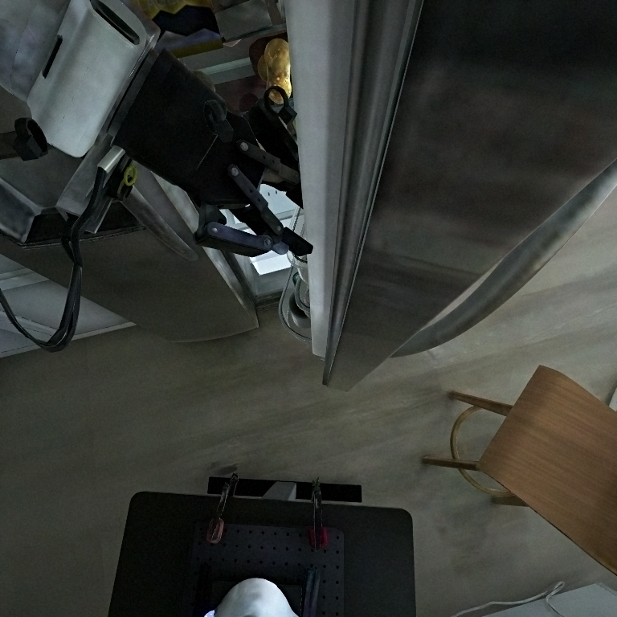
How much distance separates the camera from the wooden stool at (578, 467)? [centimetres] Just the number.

86

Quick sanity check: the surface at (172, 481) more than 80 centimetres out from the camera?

Yep

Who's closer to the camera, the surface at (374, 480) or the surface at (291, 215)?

surface at (291, 215)

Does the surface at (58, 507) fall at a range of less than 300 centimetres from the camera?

Yep

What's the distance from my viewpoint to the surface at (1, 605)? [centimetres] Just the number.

128

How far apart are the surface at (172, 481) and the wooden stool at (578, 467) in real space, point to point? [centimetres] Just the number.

140

